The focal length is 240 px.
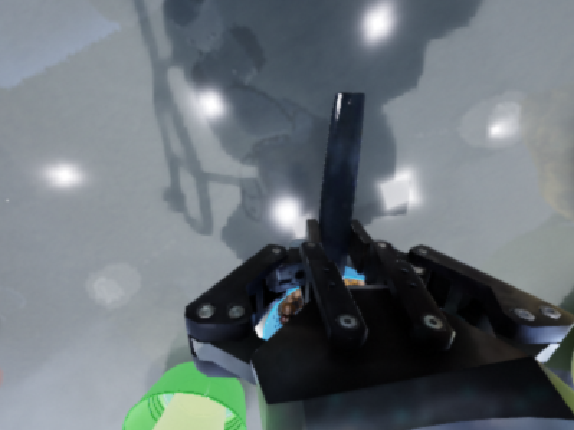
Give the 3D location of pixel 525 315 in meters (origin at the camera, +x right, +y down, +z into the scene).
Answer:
(0.080, 0.034, 0.078)

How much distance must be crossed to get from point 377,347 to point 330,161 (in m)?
0.099

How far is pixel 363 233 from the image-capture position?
14.4cm

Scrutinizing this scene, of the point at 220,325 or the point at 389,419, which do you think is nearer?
the point at 389,419

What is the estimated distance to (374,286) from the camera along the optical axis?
0.097 metres

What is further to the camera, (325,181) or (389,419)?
(325,181)

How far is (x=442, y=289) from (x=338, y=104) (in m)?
0.106

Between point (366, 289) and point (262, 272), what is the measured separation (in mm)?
44

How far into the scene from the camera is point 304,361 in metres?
0.065

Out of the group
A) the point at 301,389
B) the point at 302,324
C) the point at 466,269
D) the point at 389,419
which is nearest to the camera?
the point at 389,419

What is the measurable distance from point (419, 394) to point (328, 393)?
0.092ft

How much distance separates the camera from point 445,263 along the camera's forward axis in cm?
10.9

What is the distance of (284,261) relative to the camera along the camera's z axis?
4.60 inches

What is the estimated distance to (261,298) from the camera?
0.106 metres

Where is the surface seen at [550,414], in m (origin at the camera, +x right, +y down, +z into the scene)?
(0.036, 0.027, 0.031)

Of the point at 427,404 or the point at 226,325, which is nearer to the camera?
the point at 427,404

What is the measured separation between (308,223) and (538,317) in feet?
0.359

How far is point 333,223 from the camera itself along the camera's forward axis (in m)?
0.154

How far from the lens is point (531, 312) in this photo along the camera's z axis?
79 millimetres

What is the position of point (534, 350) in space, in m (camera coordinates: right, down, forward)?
(0.081, 0.045, 0.075)

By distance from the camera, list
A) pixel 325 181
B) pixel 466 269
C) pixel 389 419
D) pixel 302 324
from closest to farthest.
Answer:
pixel 389 419 < pixel 302 324 < pixel 466 269 < pixel 325 181

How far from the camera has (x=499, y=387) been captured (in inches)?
1.39

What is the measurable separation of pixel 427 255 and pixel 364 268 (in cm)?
3.3
